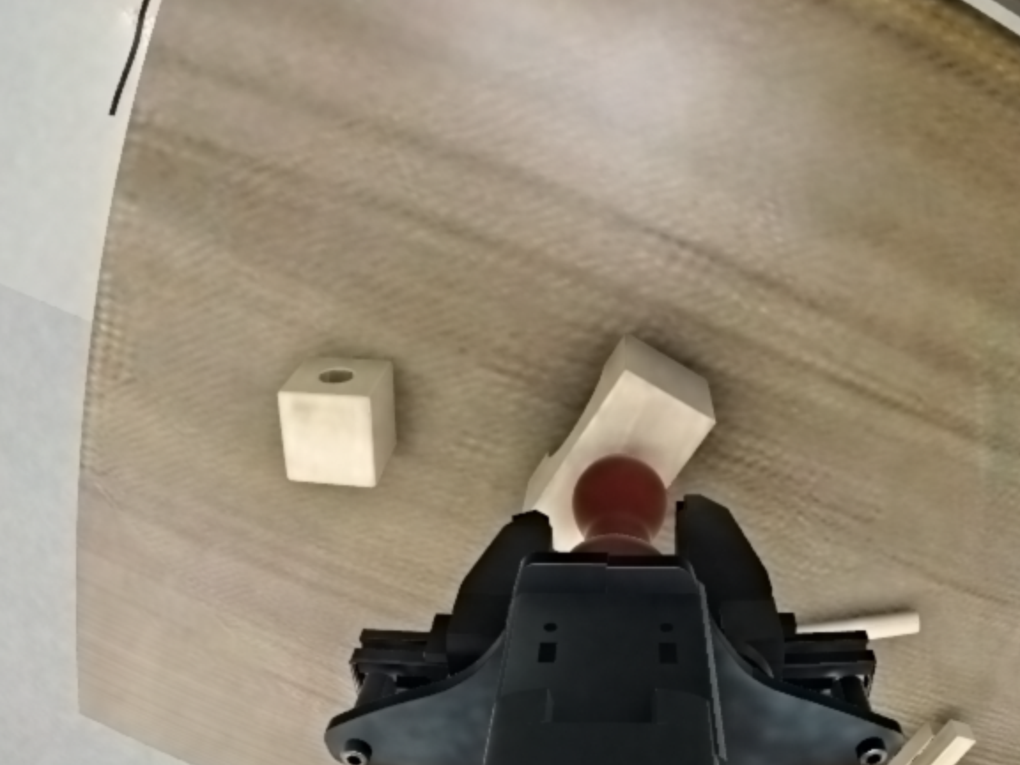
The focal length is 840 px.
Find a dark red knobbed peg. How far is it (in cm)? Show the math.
Location: (602, 517)
Opposite edges: (572, 502), (667, 505)
Size in the image = sqrt((667 - 572)**2 + (505 - 502)**2) = 95 px
True size ~ 2.4 cm
Depth = focal length * true size / size in the image = 840 * 2.4 / 95 = 21.2 cm
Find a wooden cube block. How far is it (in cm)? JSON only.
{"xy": [333, 392], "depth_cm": 22.9}
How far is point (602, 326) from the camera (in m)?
0.25
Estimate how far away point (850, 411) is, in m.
0.26
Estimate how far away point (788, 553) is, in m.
0.28
